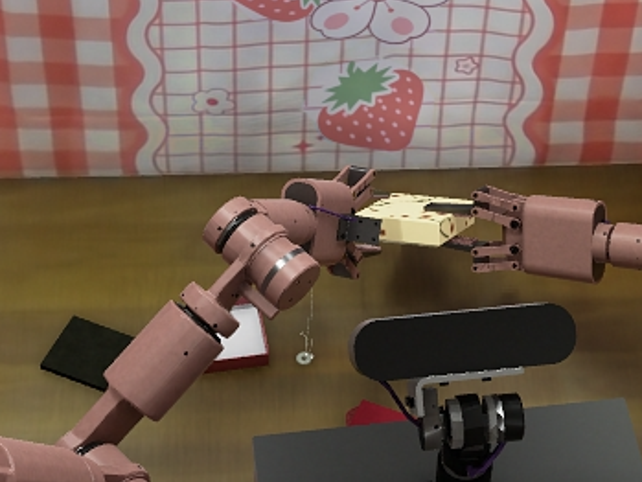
- range to the spot at (321, 0): 2.18 m.
- estimated depth of the spot at (550, 6): 2.19 m.
- distance the spot at (550, 6) to the spot at (376, 67): 0.21 m.
- range the spot at (155, 229) to the spot at (210, 346): 0.56 m.
- straight-line distance the spot at (126, 170) to the spot at (146, 287): 0.18 m.
- the spot at (146, 287) depth (from camera): 2.29 m.
- farther from lens, the spot at (210, 346) or the spot at (376, 67): The spot at (376, 67).
